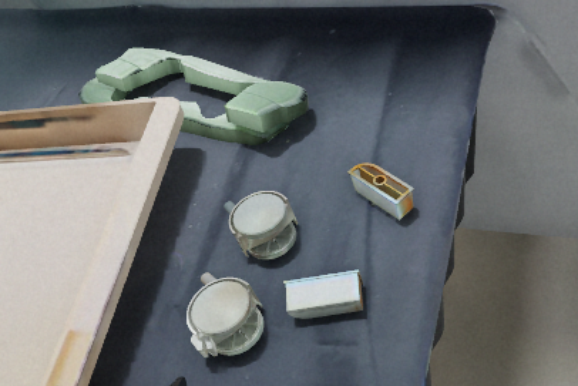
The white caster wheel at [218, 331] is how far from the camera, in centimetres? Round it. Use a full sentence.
The estimated depth of the white caster wheel at [218, 331] from the camera is 38 centimeters.

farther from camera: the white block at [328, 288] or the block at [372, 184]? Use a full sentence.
Comparing the white block at [328, 288] with the block at [372, 184], the object at greater depth is the block.

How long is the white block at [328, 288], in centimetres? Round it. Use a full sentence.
Physically, the white block at [328, 288] is about 6 centimeters in length.

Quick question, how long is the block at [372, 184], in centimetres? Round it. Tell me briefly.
Along its longest axis, the block at [372, 184] measures 6 centimeters.

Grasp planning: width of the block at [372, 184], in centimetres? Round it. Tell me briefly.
For the block at [372, 184], the width is 3 centimeters.

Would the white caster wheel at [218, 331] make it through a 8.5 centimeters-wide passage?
Yes

